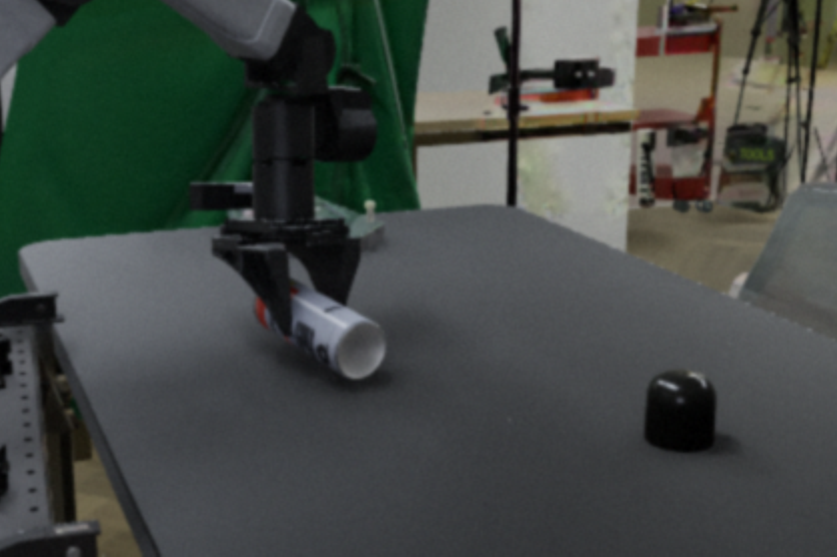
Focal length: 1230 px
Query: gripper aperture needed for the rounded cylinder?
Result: Approximately 0.052 m.
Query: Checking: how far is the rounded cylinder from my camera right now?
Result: Approximately 0.909 m.
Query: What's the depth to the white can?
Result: Approximately 1.032 m.
